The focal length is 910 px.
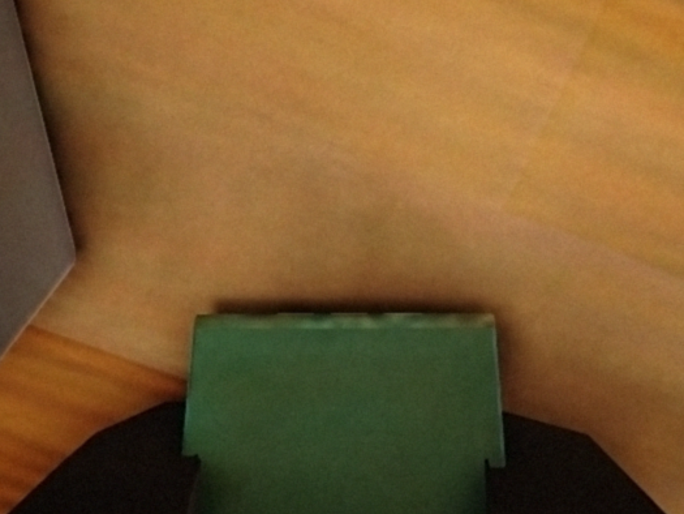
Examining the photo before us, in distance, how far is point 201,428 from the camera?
8.3 centimetres

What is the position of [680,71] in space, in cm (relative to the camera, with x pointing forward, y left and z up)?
(8.3, -3.1, 1.7)

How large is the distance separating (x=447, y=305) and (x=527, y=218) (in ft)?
0.039

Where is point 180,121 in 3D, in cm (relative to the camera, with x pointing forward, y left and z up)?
(8.6, 1.5, 1.3)

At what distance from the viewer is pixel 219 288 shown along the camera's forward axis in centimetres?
9.2

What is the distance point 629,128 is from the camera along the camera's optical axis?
0.279 feet

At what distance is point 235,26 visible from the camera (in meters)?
0.083

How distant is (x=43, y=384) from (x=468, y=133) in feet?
0.168

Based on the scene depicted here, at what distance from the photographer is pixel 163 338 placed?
0.094 metres

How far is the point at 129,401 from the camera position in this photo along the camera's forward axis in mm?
97

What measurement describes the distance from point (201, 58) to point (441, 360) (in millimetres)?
36

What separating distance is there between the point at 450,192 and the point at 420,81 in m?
0.011

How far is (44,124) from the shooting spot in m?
0.086

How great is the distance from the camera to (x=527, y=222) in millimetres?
89

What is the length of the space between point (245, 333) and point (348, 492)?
18mm

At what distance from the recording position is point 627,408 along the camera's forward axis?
0.314 feet

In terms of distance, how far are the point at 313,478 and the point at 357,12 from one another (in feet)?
0.137

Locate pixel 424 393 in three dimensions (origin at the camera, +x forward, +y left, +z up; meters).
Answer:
(0.084, -0.008, -0.013)
